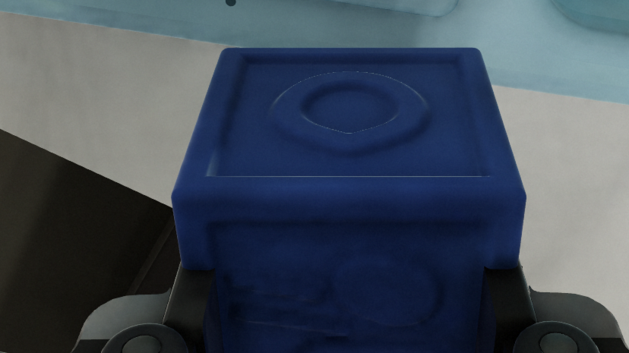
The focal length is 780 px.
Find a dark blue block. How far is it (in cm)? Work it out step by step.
Pixel: (355, 179)
Endpoints: (172, 204), (525, 204)
Size in pixels = 525 − 172 = 353 px
Actual size ≈ 5.3 cm
Distance = focal length × actual size / size in pixels = 780 × 5.3 / 353 = 11.7 cm
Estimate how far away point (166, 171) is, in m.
0.362
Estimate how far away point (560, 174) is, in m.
0.362
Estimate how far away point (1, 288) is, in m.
1.258
